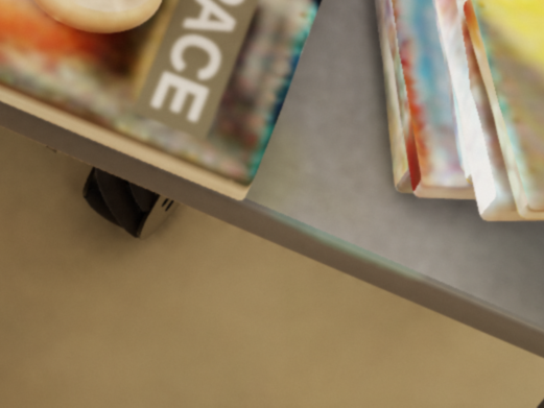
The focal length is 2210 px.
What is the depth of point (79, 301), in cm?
196.8
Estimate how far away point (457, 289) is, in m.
1.169
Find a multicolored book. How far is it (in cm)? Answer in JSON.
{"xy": [435, 165], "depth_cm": 115.9}
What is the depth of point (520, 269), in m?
1.187
